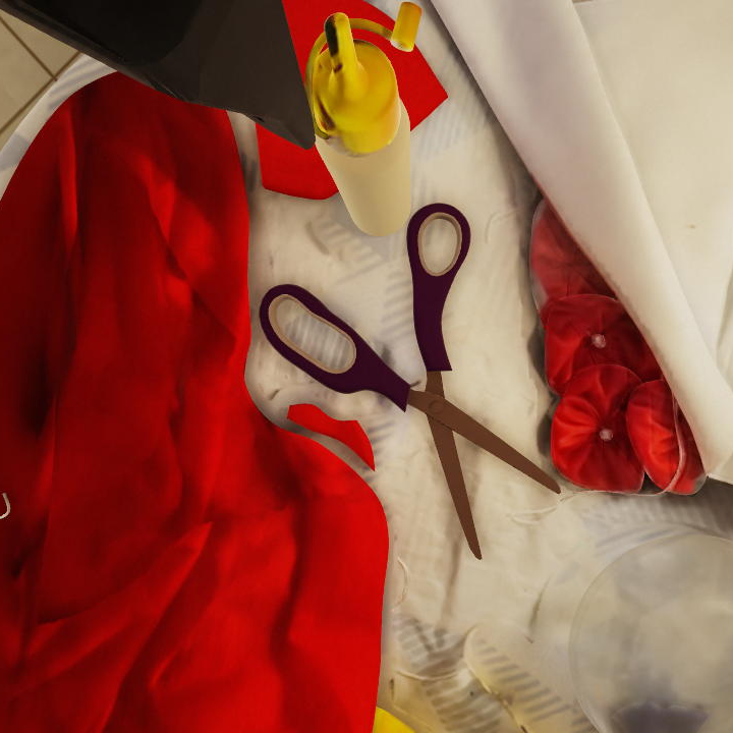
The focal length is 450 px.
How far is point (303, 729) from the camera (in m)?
0.225
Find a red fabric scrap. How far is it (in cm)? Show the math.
Location: (350, 439)
Edge pixels: (296, 404), (372, 450)
Apparent size = √((372 - 296)² + (450 - 404)²) = 89 px
True size ≈ 5.0 cm
Depth = focal length · true size / apparent size = 450 · 5.0 / 89 = 25.3 cm
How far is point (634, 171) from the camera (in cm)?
21.7
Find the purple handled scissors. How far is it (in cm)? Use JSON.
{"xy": [436, 357], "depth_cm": 24.7}
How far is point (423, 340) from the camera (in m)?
0.247
